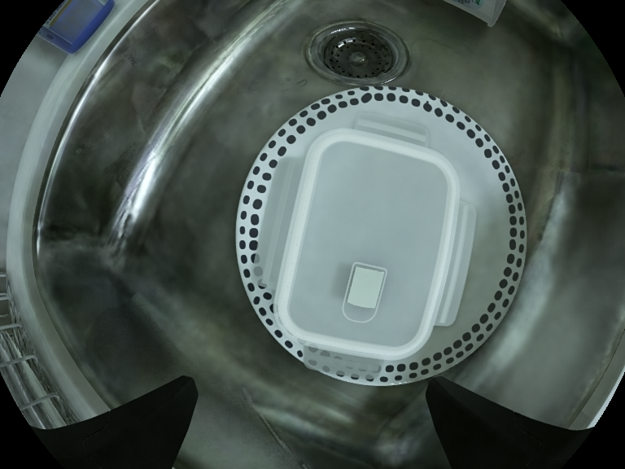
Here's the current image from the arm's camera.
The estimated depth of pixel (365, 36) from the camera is 8.2 inches.
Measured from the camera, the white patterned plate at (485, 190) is 6.7 inches away.
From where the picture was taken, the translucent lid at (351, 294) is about 6.8 inches away.
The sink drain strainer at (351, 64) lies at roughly 8.8 inches from the camera.
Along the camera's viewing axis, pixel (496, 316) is 6.2 inches out.
